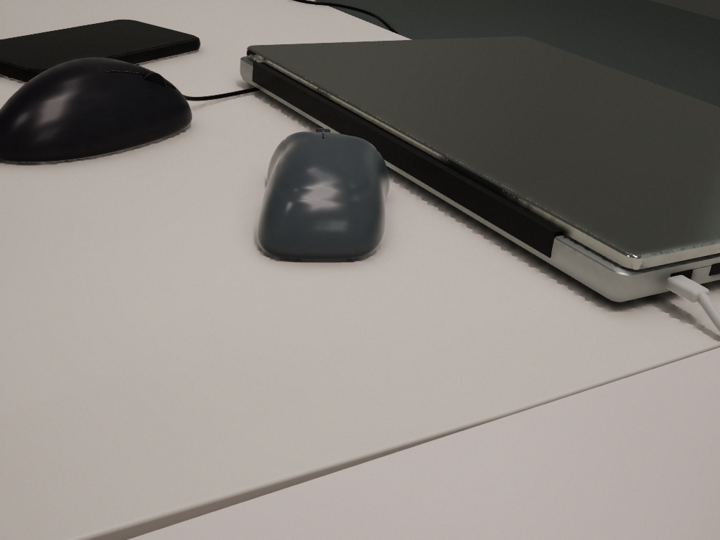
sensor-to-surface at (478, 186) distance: 0.451 metres.
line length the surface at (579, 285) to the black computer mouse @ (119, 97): 0.237 metres.
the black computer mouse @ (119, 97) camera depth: 0.495 metres.
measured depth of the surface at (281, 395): 0.314 metres.
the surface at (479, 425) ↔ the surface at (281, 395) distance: 0.061 metres.
